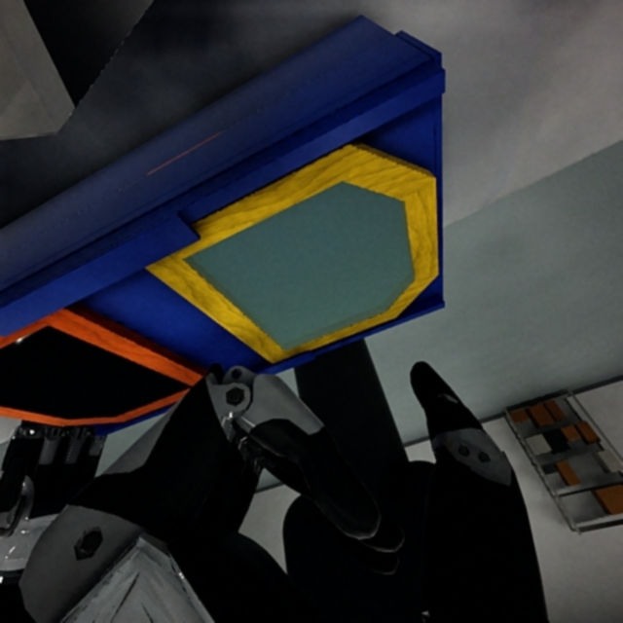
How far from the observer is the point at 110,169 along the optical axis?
156 millimetres

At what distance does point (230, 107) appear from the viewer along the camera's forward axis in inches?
5.38

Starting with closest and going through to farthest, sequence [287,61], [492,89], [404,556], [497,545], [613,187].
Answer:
1. [497,545]
2. [287,61]
3. [492,89]
4. [404,556]
5. [613,187]

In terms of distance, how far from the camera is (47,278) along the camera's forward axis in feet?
0.39

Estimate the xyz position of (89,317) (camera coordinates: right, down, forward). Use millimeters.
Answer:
(-110, 3, 143)

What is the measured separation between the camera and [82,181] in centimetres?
16.5

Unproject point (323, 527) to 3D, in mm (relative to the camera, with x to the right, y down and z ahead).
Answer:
(13, 230, 310)

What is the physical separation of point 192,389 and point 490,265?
1.92 meters

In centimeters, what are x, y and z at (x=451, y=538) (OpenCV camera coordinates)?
(4.2, 6.9, 8.8)

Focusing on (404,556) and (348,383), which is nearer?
(404,556)

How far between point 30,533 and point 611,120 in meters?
0.61

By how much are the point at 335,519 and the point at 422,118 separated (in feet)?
0.41

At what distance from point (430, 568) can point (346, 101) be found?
149mm

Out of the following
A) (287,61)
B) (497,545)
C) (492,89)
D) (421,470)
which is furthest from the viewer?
(421,470)

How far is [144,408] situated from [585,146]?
0.40m

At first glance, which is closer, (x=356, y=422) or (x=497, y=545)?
(x=497, y=545)

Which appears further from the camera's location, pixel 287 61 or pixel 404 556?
pixel 404 556

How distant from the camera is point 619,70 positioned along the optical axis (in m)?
0.18

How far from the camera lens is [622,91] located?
19.1 cm

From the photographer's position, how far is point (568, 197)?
1350mm

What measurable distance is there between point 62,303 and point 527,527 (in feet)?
0.63

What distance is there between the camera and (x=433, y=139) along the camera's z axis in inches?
4.44

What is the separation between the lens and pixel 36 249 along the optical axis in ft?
0.45
